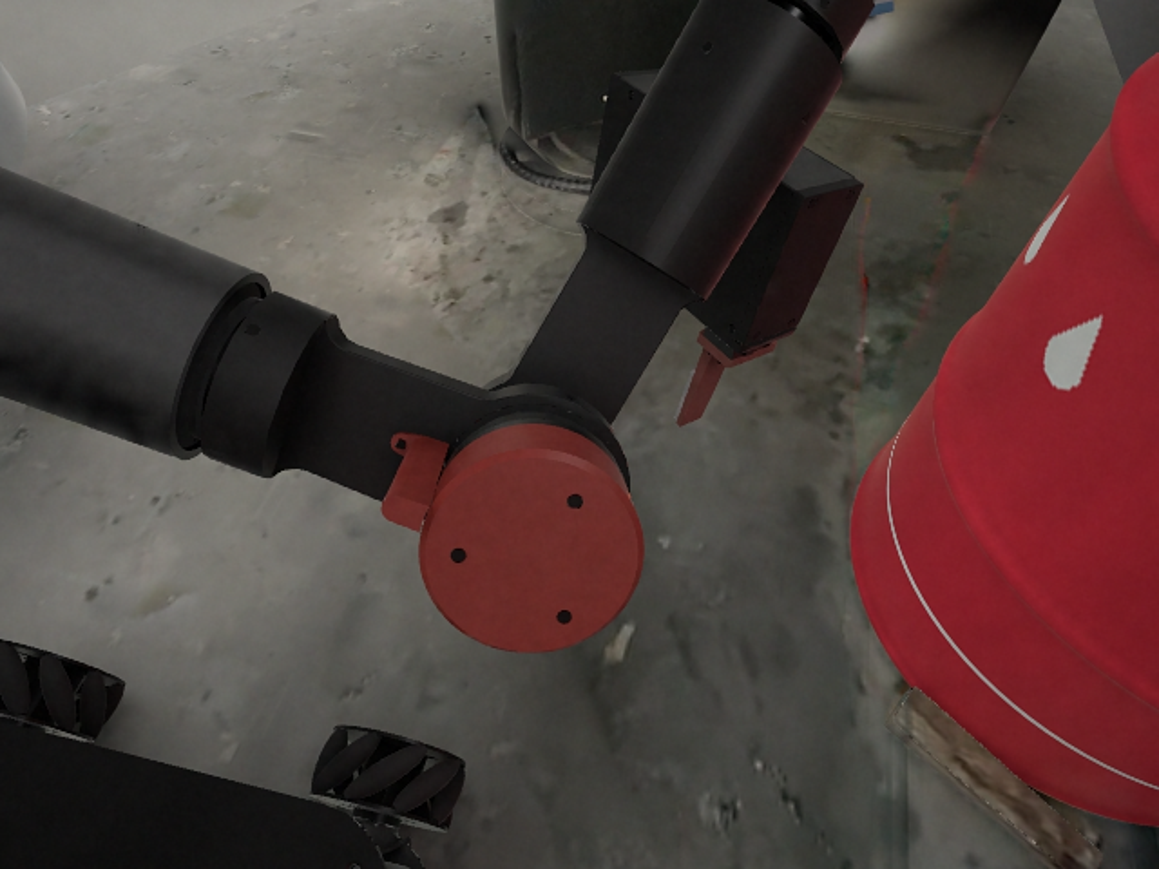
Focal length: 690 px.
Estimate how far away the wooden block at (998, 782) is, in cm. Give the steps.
True span ≈ 5.5 cm
Edges: (977, 806), (1010, 770)
Apparent span = √((1010 − 977)² + (806 − 770)²) = 49 px
Distance from the camera = focal length × true span / apparent span = 690 × 5.5 / 49 = 77.4 cm
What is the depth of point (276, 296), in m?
0.22
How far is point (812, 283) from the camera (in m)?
0.35
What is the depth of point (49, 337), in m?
0.19
